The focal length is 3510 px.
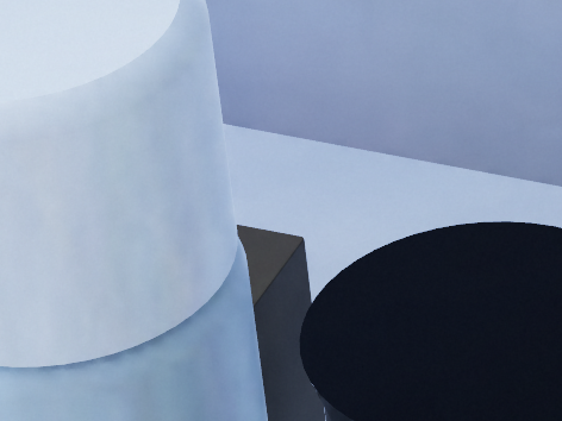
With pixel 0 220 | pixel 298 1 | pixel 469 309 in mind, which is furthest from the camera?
pixel 298 1

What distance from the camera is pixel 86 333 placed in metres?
0.561

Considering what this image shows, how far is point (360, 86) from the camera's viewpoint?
87.6cm

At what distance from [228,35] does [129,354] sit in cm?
32.7

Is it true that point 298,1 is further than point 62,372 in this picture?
Yes

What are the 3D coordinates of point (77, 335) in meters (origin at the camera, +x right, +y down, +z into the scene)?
(-0.032, 0.020, 0.561)

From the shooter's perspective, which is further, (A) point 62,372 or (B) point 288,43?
(B) point 288,43

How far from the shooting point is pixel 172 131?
0.552 meters

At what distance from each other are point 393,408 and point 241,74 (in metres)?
0.210

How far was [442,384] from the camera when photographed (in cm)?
70.2

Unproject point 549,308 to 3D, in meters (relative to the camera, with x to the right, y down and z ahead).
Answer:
(0.055, 0.020, 0.719)

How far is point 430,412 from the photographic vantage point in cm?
69.6

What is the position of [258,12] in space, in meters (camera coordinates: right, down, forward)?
(-0.006, -0.050, 0.877)

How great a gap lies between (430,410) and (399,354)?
20 millimetres

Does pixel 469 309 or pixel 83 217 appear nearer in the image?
pixel 83 217

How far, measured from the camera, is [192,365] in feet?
1.883

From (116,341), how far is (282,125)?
1.100 feet

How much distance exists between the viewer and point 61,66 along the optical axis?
21.48 inches

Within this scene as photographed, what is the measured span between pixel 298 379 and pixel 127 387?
210 millimetres

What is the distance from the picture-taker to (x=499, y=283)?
72.8 cm

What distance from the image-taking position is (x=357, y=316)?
2.374ft

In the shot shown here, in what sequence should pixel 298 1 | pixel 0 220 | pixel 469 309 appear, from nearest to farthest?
pixel 0 220 → pixel 469 309 → pixel 298 1

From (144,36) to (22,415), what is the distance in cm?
6.6
